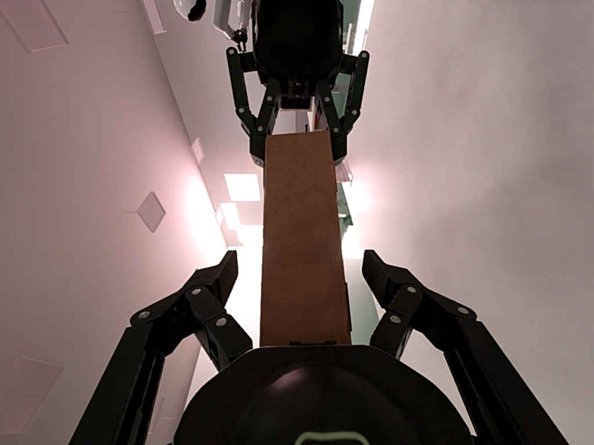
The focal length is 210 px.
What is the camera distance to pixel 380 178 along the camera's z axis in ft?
1.754

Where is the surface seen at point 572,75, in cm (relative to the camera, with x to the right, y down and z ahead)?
(22.4, -12.0, 17.0)

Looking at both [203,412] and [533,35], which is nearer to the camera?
[203,412]

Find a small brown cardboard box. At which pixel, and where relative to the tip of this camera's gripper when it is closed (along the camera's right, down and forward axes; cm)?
(311,290), offset (0.6, 1.7, -4.5)

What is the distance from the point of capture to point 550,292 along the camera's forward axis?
0.184 m

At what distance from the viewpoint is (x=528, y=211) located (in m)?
0.202

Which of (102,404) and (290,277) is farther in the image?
(290,277)

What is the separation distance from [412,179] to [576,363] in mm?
296

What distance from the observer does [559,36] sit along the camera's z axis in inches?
7.02

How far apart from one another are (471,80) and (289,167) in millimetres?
287

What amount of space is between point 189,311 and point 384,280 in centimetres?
10.5

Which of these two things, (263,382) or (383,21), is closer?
(263,382)

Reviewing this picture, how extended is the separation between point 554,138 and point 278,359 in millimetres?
282

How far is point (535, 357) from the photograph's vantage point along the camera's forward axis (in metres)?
0.196

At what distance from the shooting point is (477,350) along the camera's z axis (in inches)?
2.98

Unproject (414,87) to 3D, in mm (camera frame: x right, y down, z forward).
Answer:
(217, -250, 387)

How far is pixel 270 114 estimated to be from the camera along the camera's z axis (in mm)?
168

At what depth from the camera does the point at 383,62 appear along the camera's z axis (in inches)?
20.23
